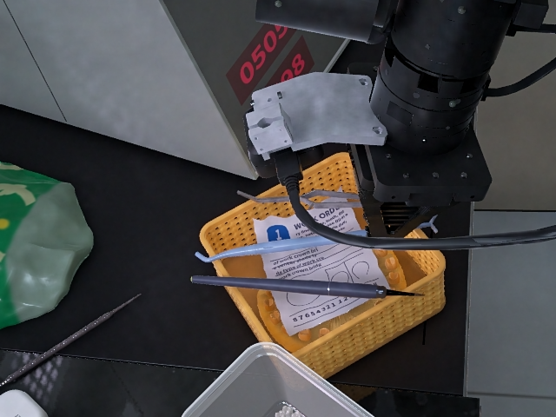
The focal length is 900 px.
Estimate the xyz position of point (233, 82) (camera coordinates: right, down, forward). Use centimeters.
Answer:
(-3.3, -9.4, 67.4)

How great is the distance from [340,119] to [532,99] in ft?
3.148

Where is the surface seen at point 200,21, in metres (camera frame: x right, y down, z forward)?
(-0.055, -0.132, 0.635)

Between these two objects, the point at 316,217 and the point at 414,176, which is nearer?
the point at 414,176

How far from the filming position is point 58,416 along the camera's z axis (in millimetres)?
623

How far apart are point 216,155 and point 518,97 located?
0.797 meters

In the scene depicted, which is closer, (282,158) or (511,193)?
(282,158)

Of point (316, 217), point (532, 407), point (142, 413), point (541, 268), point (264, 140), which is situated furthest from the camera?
point (541, 268)

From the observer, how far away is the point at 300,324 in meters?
0.604

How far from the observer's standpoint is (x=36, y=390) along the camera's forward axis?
0.639 metres

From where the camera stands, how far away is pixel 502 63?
1.334 meters

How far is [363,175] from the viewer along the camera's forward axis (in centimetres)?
50.7

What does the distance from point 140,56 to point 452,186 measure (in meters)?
0.280

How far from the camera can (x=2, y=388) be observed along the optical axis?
0.645 m

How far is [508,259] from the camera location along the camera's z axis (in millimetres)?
1536

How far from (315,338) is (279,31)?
251 millimetres

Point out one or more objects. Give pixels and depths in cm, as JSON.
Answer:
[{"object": "fine paint brush", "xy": [291, 284], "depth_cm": 58.9}, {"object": "metal tweezers", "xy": [332, 194], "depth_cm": 63.6}, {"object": "pointed probe", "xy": [84, 330], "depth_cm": 65.9}]

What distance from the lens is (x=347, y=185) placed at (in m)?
0.687
